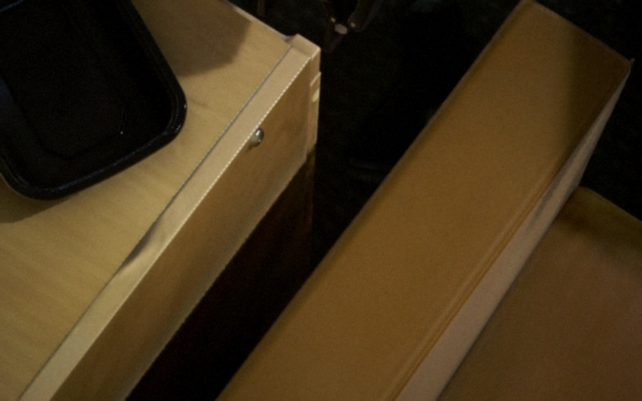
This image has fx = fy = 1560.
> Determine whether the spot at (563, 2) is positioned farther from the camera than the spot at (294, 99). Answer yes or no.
Yes
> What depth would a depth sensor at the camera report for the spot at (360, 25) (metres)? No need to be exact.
1.2 m
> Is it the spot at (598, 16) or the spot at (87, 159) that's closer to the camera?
The spot at (87, 159)
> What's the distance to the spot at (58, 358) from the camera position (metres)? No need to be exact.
1.1 m
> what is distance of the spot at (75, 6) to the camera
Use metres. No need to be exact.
1.2 m
